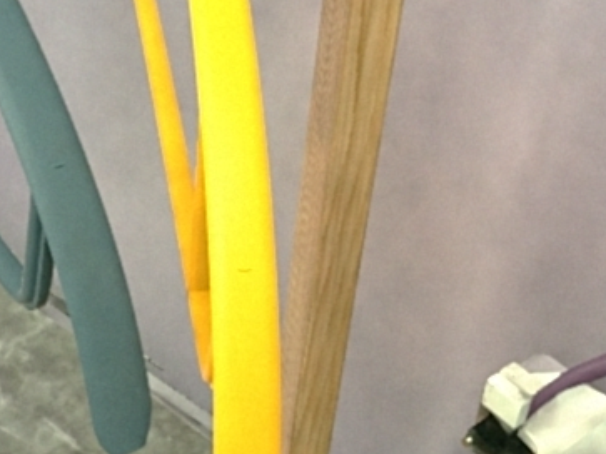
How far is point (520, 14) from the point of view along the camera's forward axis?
0.506 meters

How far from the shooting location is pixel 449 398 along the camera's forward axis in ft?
2.083

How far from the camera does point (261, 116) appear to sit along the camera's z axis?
0.214m

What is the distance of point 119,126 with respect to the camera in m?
0.724

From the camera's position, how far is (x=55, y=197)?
21.6 centimetres

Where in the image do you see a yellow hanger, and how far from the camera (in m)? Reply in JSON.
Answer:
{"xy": [241, 344], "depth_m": 0.208}

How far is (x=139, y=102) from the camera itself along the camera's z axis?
0.701 meters

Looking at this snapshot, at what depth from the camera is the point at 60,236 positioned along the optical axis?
21.6 cm

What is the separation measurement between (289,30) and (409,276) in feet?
0.452

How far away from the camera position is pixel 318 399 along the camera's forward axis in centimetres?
42.8

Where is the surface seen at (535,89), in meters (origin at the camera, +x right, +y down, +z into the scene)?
(0.102, -0.061, 0.517)

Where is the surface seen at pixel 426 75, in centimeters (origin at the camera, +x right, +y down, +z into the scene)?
(5.8, -7.0, 55.3)
